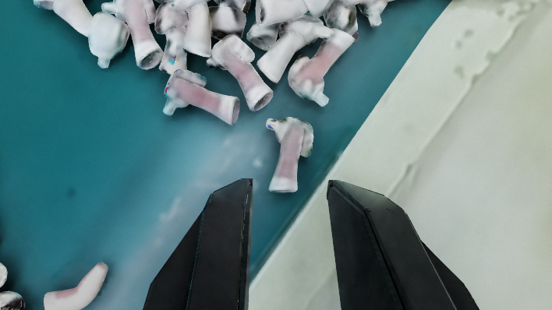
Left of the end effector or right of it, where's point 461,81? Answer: right
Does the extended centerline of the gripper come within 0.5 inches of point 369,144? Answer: nope
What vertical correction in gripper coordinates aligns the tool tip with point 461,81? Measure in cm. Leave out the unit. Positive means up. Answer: 1.8
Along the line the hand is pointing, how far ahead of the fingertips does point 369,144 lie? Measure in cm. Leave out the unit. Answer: 2.4
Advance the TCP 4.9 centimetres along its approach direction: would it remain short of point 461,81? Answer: nope
